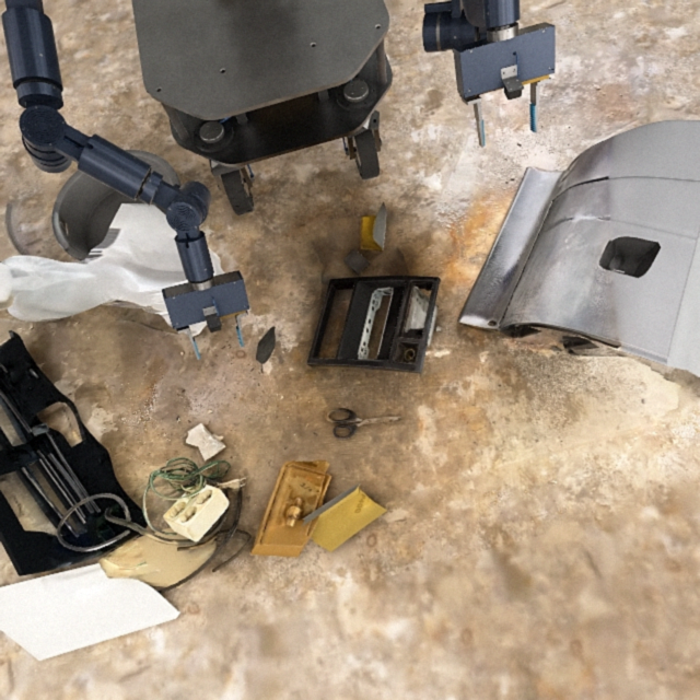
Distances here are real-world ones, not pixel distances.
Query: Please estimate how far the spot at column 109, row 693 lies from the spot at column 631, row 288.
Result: 1335 millimeters.
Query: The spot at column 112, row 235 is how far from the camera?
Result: 1311 millimeters.
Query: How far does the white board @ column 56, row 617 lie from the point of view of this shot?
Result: 1180 millimeters.
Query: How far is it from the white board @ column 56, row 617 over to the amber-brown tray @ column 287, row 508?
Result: 542 millimeters.
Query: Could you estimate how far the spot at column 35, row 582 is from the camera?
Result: 1210 millimeters.
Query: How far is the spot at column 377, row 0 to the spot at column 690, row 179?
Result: 785 millimeters.
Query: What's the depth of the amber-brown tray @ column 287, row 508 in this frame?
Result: 1198 millimeters.
